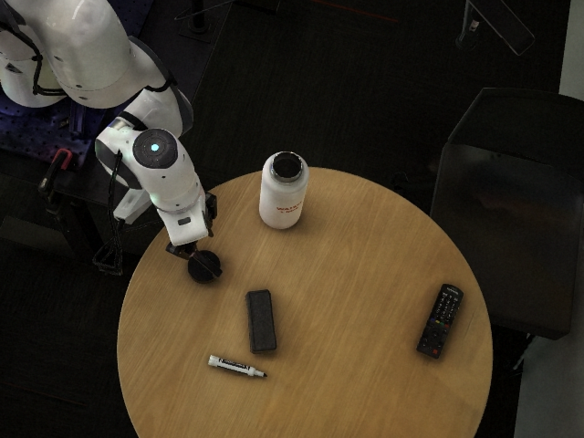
How far does the camera sit from the white bottle at [275, 195] in m? Answer in JSON. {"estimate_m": 1.45}
How far away from the viewer does the black duster at [258, 299] sit in m? Answer in JSON. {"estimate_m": 1.53}
At what distance from the camera does the black remote control at [445, 300] appear in m? Answer in JSON. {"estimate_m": 1.56}
Based on this photo, what's the distance between the black duster at [258, 299] and the white bottle at [275, 195] in m? Answer in JSON. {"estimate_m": 0.23}
